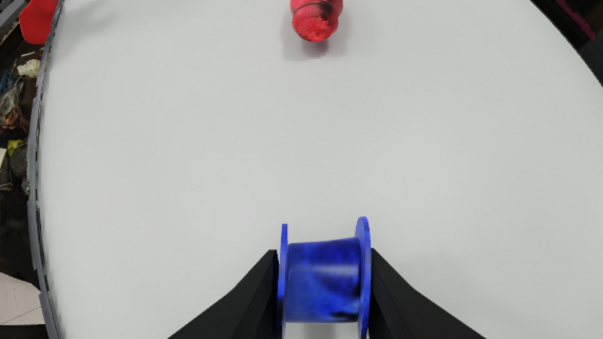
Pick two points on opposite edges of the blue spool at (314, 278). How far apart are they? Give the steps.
True span ≈ 2.8 cm
Edge pixels: (278, 278), (370, 280)
Span in the image = √((370 − 278)² + (280 − 278)²) = 92 px
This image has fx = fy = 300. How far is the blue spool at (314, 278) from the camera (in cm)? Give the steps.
Depth = focal length × true span ÷ span in the image = 300 × 2.8 ÷ 92 = 9.1 cm
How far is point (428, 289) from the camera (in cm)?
15.1
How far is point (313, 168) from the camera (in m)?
0.167
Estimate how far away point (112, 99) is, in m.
0.182
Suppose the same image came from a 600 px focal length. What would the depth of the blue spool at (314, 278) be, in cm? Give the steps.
Depth = focal length × true span ÷ span in the image = 600 × 2.8 ÷ 92 = 18.3 cm
